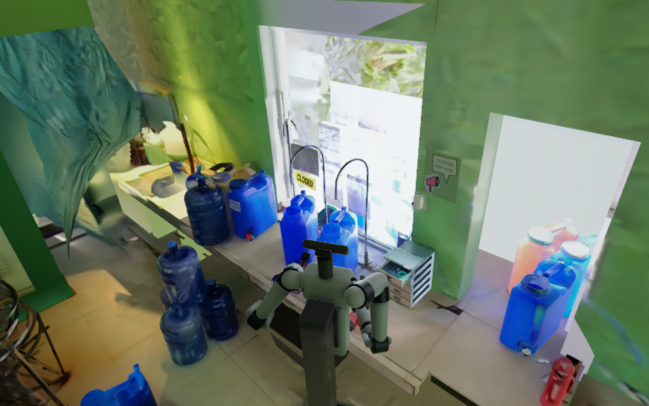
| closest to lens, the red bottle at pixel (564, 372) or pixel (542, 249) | the red bottle at pixel (564, 372) |
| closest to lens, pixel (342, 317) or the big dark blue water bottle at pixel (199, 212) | pixel (342, 317) |
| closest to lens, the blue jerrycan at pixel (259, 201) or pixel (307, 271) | pixel (307, 271) |
